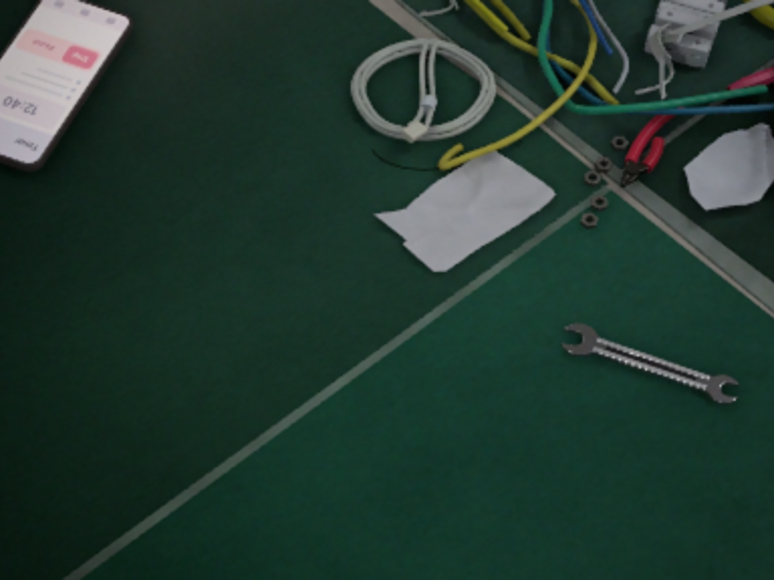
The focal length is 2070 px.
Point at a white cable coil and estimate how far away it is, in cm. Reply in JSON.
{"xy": [404, 49], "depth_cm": 162.7}
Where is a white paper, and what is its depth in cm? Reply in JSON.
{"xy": [736, 154], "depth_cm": 159.2}
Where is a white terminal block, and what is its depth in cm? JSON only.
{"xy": [680, 29], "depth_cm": 163.0}
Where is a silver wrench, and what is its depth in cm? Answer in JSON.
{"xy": [662, 371], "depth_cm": 146.5}
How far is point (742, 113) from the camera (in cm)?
162.1
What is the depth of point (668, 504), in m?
1.408
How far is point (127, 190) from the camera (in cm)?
153.4
